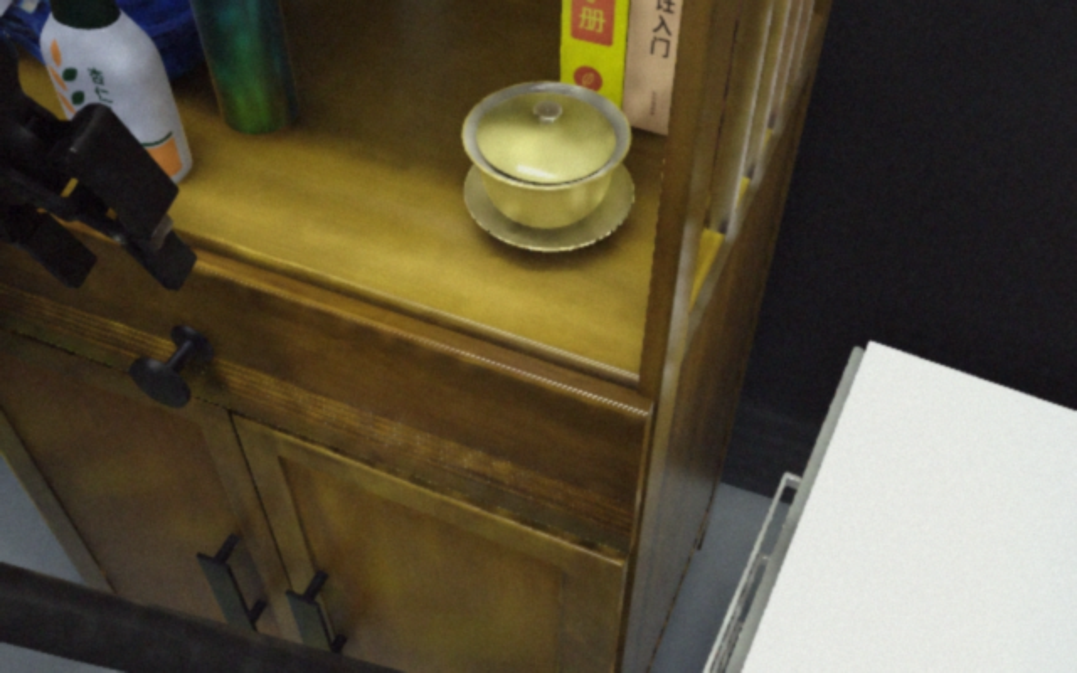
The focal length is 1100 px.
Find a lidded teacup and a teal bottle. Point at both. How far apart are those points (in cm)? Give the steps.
Lidded teacup: at (515, 190), depth ≈ 63.1 cm
Teal bottle: at (266, 93), depth ≈ 72.7 cm
Gap across the image ≈ 18.3 cm
Depth gap = 72.7 - 63.1 = 9.6 cm
Distance = √(gap across the image² + depth gap²) = √(18.3² + 9.6²) = 20.7 cm
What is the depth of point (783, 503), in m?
1.471
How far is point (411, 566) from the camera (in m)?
0.886
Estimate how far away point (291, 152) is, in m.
0.741
